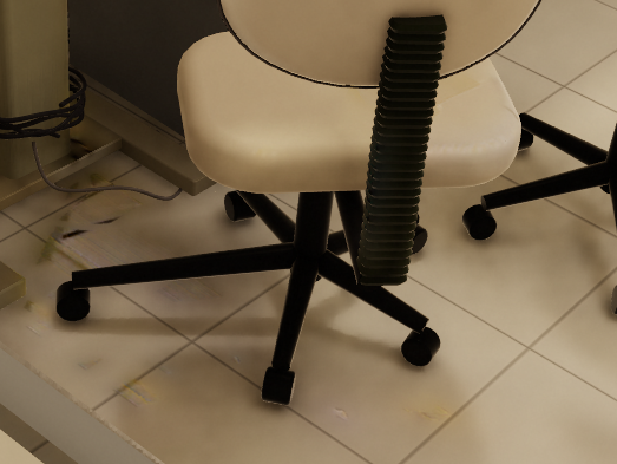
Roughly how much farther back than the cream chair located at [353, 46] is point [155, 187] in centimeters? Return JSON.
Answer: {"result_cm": 83}
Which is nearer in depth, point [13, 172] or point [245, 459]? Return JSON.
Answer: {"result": "point [245, 459]"}
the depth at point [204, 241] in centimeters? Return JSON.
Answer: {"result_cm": 209}
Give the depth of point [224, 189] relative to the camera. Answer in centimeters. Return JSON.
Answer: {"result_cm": 220}
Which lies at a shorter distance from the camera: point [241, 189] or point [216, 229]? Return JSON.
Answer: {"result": "point [241, 189]"}
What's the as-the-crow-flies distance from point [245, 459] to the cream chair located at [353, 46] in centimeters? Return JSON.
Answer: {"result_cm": 63}
